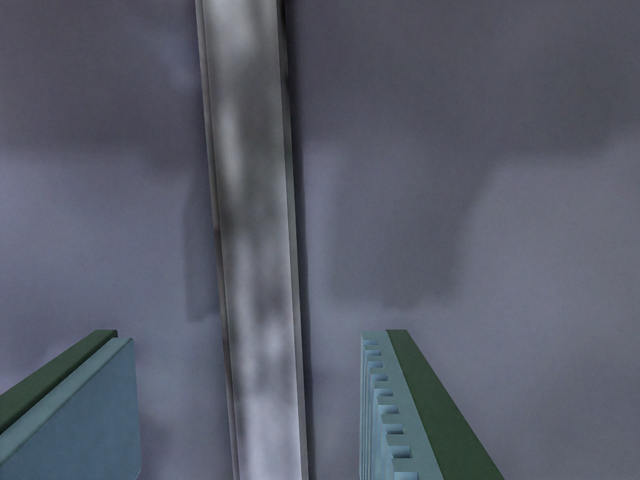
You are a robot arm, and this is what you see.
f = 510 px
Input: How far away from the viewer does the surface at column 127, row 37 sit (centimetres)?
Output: 10.2
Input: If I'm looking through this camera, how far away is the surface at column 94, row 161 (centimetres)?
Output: 10.5
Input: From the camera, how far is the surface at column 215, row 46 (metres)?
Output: 0.094
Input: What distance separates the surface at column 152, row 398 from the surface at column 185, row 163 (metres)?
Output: 0.053
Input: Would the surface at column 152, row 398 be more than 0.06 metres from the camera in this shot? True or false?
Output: True
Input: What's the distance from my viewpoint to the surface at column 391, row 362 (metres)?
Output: 0.067
